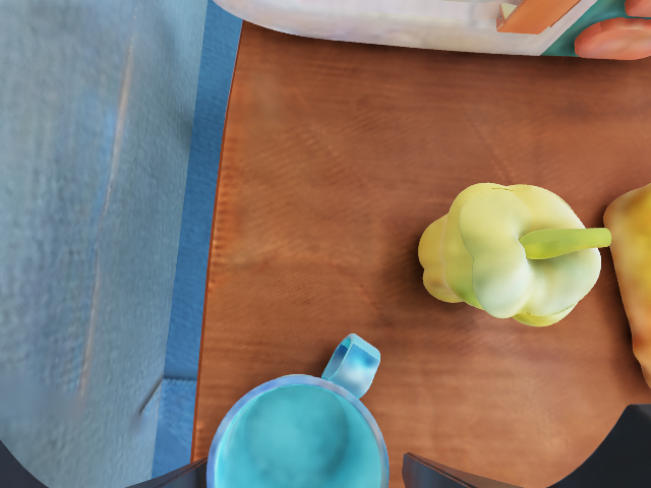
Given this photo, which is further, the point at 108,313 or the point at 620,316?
the point at 108,313

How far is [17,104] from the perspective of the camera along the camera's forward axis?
16.3cm

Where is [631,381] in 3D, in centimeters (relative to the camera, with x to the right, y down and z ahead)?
(14.2, 6.5, 17.9)

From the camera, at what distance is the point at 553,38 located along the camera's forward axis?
0.579 feet

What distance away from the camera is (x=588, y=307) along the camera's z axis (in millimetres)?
182

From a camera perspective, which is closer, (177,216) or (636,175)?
(636,175)

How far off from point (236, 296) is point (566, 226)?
13.1 cm

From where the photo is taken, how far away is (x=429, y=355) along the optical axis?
0.563ft

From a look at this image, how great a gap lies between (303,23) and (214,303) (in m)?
0.139

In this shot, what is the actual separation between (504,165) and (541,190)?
5.8 centimetres

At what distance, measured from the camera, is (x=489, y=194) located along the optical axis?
5.24 inches

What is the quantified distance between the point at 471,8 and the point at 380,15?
4.0 centimetres

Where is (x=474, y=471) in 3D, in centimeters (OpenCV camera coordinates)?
(6.6, 10.1, 16.6)

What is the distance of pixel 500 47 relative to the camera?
184 millimetres

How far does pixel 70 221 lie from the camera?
0.200 meters

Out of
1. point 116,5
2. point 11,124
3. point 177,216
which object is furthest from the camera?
point 177,216

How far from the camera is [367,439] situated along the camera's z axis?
135mm
